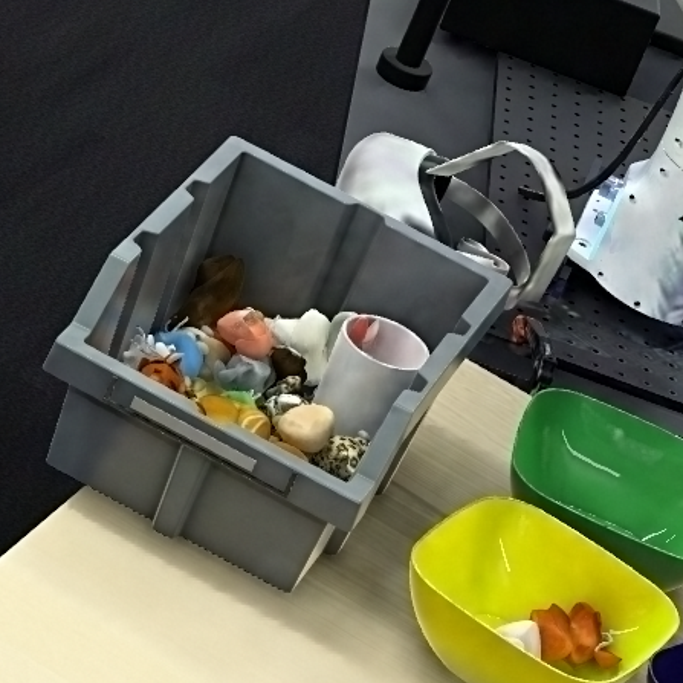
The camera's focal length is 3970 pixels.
What is the direct line distance between the gray plastic bin at (361, 248) and the dark rectangular box at (601, 5)? In cm, please. Digits only.
86
Work out how far the headset at (404, 191) is from the camera's viewpoint. In cm, please. Digits only.
363
depth check: the gray plastic bin at (361, 248) vs the dark rectangular box at (601, 5), which is farther
dark rectangular box
Estimate how far the point at (408, 164) lies from the point at (541, 666) in the physical scene. In cm, please. Digits only.
78
Guess how far the point at (78, 495) is from the lens. In cm, please. Digits only.
312
The point at (541, 666) and the point at (549, 248): how much farther off is the second one? In cm, please. Digits only.
60
Give me the range from the camera to the point at (676, 449). In cm, please. Digits only.
339
